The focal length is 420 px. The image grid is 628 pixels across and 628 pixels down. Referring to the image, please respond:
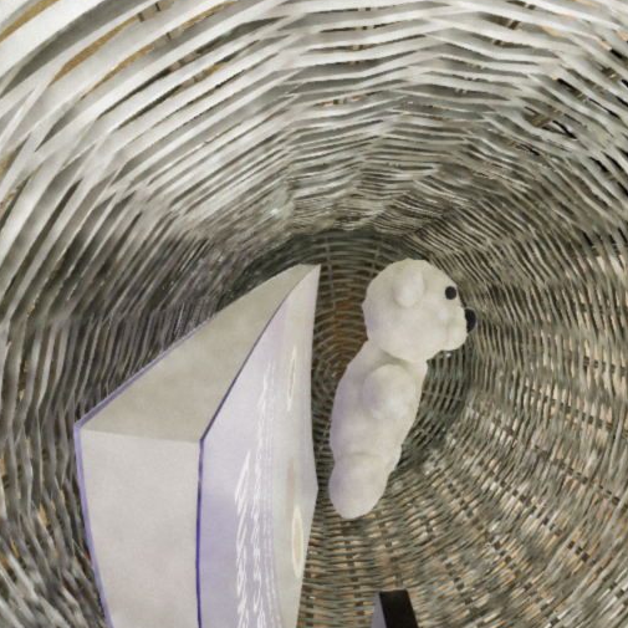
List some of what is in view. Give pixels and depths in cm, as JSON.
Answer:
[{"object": "grey wicker basket", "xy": [189, 156], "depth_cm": 7.8}, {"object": "plush bear", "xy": [412, 331], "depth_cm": 18.3}]

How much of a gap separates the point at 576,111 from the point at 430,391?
0.214m

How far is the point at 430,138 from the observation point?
0.377ft

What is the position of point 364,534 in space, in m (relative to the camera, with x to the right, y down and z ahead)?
(0.034, 0.139, 0.239)

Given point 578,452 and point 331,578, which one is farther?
point 331,578

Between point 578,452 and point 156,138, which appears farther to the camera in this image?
point 578,452

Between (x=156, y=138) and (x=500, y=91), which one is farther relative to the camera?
(x=500, y=91)

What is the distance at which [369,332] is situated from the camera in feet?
0.671

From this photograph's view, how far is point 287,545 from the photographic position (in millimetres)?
157

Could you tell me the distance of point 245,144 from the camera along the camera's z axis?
0.089 metres

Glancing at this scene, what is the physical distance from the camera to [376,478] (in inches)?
7.50

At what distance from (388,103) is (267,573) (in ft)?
0.444

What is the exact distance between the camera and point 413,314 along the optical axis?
18.2 centimetres

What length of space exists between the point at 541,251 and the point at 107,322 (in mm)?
168

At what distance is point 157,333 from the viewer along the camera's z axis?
0.499 feet

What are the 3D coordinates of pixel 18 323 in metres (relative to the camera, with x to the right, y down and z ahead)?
(-0.056, 0.002, 0.066)

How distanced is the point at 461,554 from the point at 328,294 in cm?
17.2

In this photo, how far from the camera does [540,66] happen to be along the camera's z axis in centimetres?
7.2
